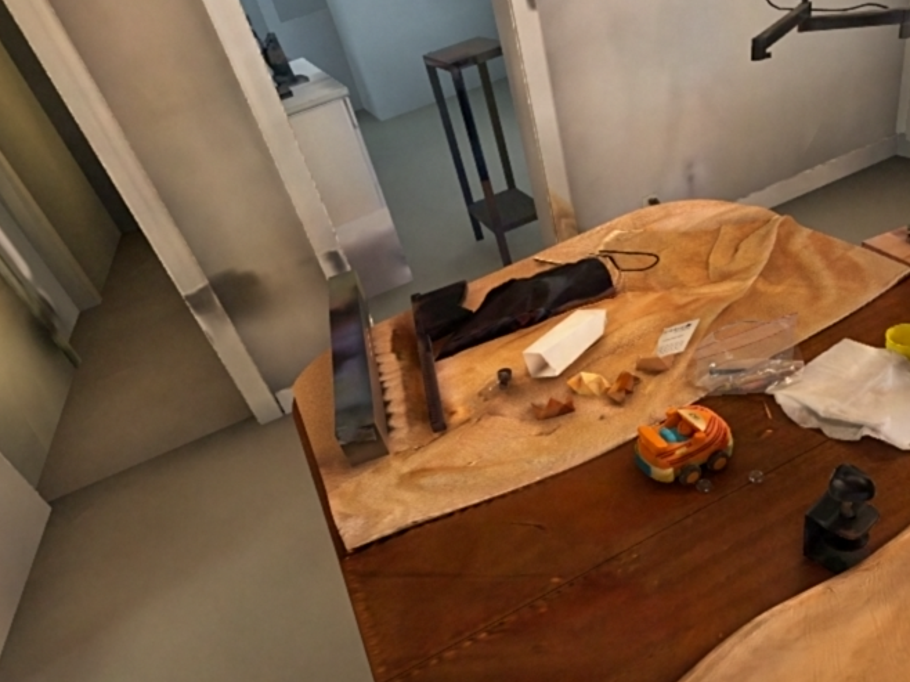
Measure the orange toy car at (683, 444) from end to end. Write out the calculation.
Physical size ≈ 11.9 cm
Endpoints: (641, 468), (724, 422)
Size in the image = √((724 - 641)² + (468 - 422)²) = 95 px
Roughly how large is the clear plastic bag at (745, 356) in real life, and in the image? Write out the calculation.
Physical size ≈ 14.5 cm
Endpoints: (697, 364), (799, 349)
Size in the image = √((799 - 697)² + (364 - 349)²) = 103 px
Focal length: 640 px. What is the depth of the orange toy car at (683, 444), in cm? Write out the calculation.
Depth = focal length · physical size / size in the image = 640 · 11.9 / 95 = 80.2 cm
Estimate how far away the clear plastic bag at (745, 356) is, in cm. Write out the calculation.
Depth = focal length · physical size / size in the image = 640 · 14.5 / 103 = 90.1 cm
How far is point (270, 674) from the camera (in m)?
1.620
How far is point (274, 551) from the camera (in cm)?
195.9
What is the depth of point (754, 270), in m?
1.136
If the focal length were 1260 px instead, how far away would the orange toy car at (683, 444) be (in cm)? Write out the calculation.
Depth = focal length · physical size / size in the image = 1260 · 11.9 / 95 = 157.8 cm
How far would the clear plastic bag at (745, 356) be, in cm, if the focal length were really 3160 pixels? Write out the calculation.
Depth = focal length · physical size / size in the image = 3160 · 14.5 / 103 = 444.9 cm
